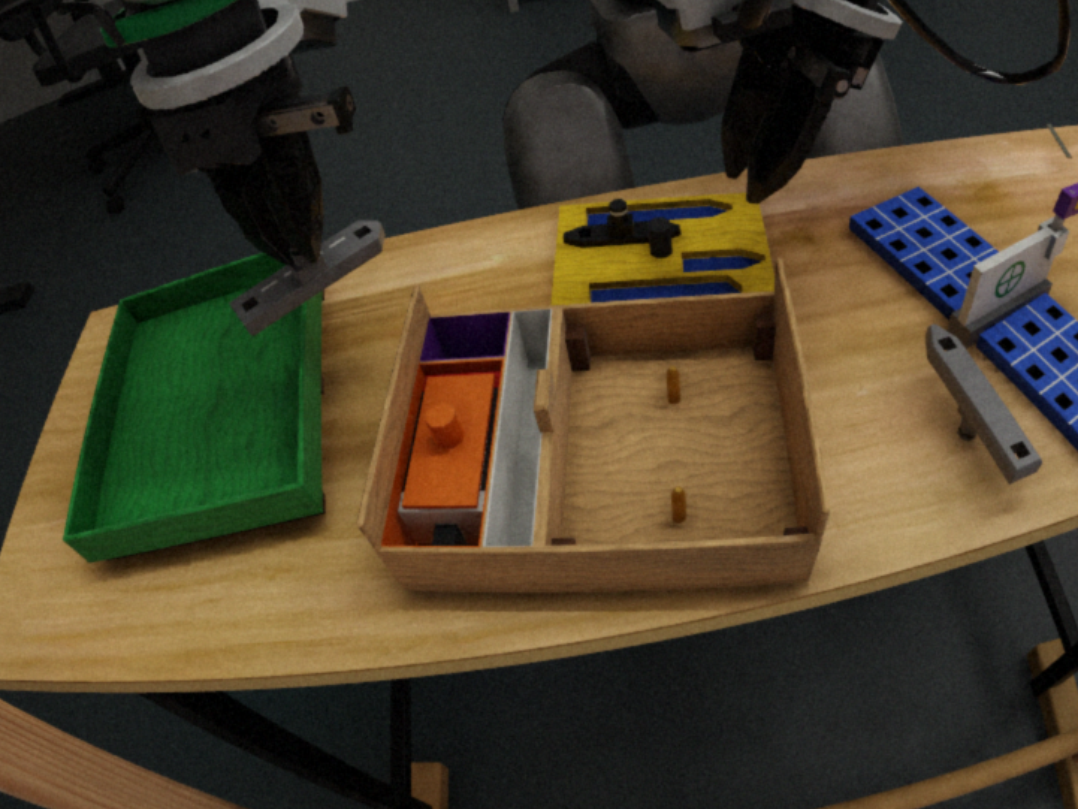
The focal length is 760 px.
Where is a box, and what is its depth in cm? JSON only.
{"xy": [695, 435], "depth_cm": 35.5}
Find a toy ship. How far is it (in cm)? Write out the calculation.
Pixel: (334, 266)
Edges: (234, 312), (373, 221)
Span in pixels = √((373 - 234)² + (312 - 221)²) = 166 px
Physical span ≈ 8.2 cm
Distance from the camera = focal length · physical span / span in pixels = 760 · 8.2 / 166 = 37.5 cm
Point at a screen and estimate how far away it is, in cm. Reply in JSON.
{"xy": [1015, 277], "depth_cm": 34.4}
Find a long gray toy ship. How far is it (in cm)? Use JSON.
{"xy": [965, 385], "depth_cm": 31.2}
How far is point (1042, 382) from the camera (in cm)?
32.5
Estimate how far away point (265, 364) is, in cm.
42.4
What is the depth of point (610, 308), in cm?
37.2
